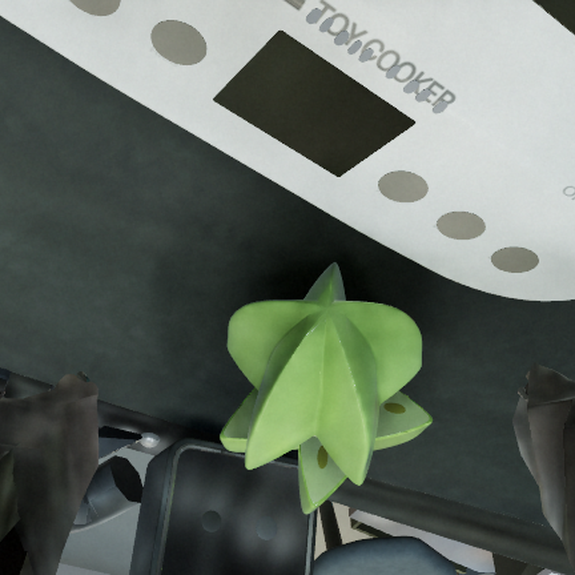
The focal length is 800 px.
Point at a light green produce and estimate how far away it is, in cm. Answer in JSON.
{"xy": [294, 372], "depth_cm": 15.8}
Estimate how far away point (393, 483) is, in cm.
26.5
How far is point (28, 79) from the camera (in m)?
0.161
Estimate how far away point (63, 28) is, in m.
0.126
